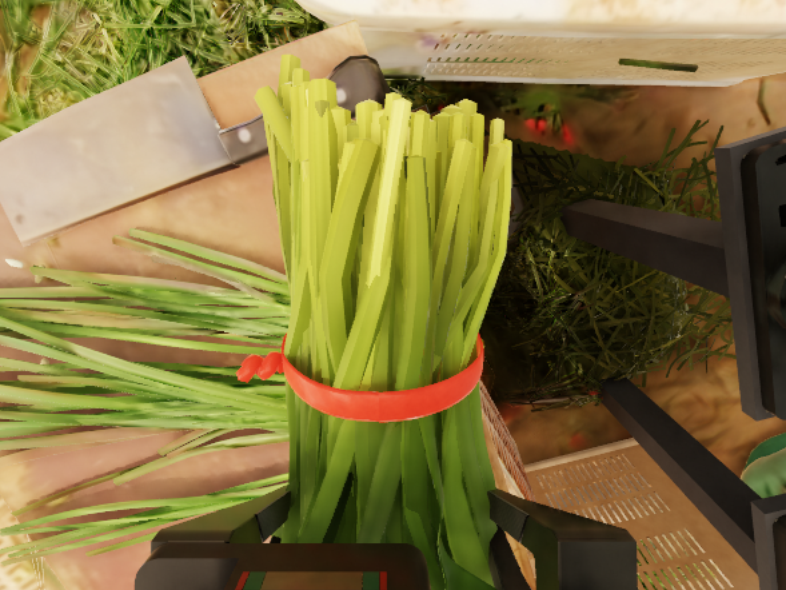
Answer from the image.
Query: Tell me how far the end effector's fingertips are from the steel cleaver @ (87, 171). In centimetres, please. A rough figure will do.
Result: 27 cm
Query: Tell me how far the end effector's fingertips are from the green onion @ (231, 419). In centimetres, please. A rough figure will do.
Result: 16 cm
